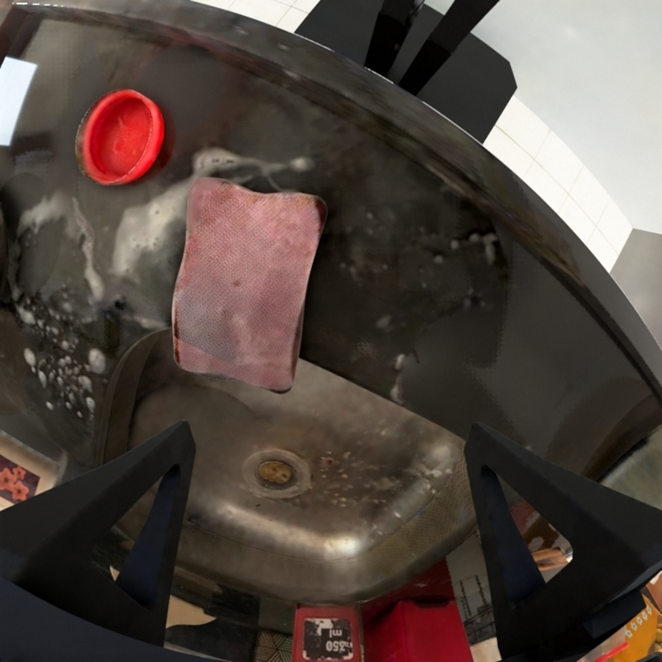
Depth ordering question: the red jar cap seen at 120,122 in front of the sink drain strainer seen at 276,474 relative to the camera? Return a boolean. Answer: true
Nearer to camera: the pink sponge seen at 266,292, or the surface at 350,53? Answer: the pink sponge seen at 266,292
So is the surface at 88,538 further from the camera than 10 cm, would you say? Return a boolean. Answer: false
